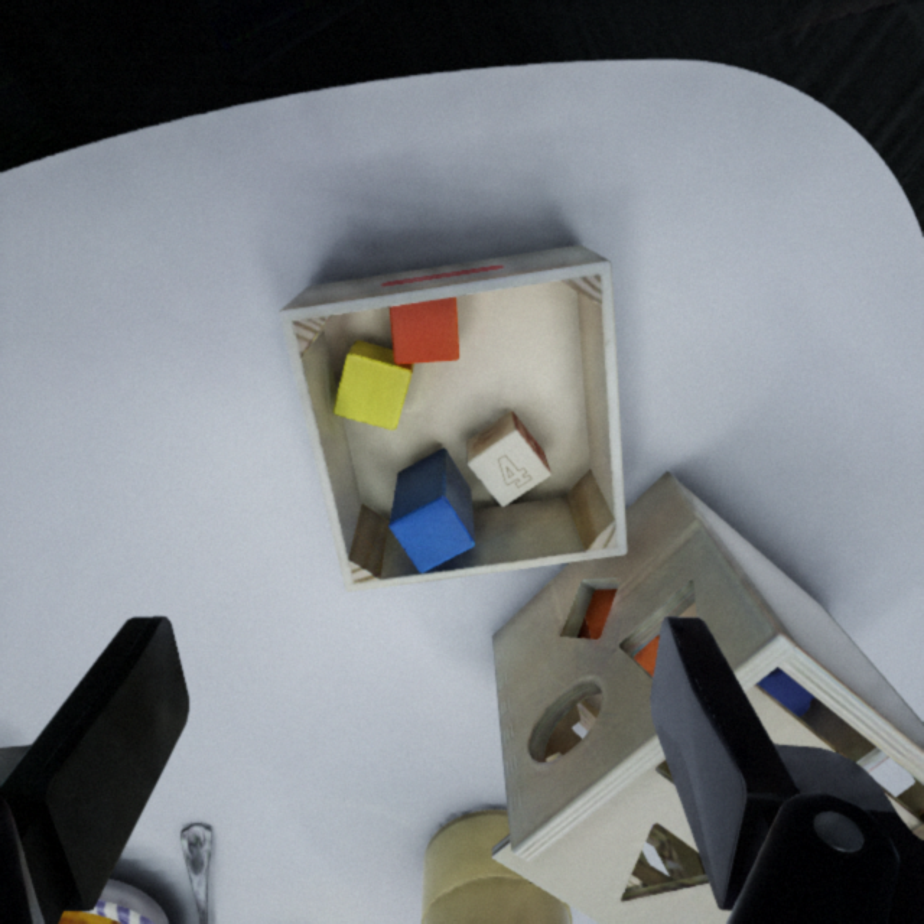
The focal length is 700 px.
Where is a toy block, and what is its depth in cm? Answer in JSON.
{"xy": [511, 445], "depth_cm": 32.7}
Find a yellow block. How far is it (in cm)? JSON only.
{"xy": [361, 390], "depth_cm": 31.6}
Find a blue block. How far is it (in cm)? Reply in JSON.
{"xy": [430, 508], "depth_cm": 30.6}
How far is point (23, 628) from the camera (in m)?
0.402
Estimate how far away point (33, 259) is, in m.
0.323
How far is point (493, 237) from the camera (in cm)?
32.3
